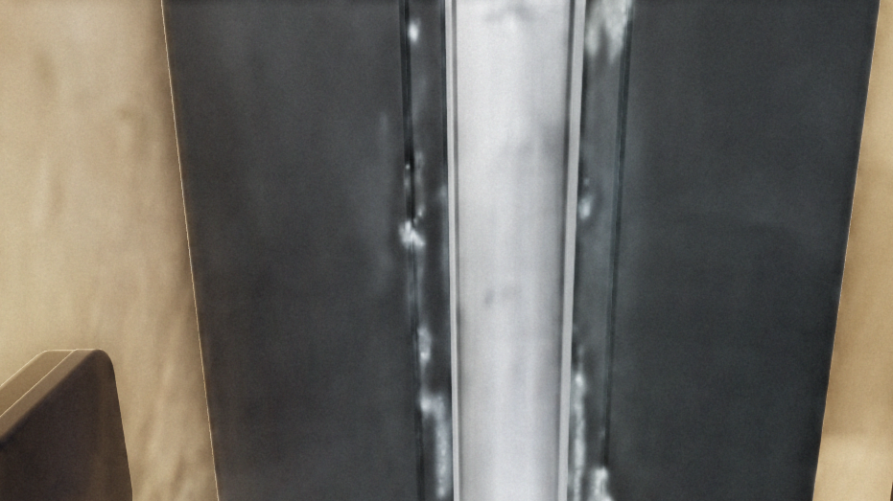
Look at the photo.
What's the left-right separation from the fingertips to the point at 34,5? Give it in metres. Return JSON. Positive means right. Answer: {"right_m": -0.054}
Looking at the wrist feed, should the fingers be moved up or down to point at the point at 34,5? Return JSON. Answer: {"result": "up"}
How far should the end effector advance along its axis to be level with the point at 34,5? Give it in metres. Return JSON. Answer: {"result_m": 0.007}
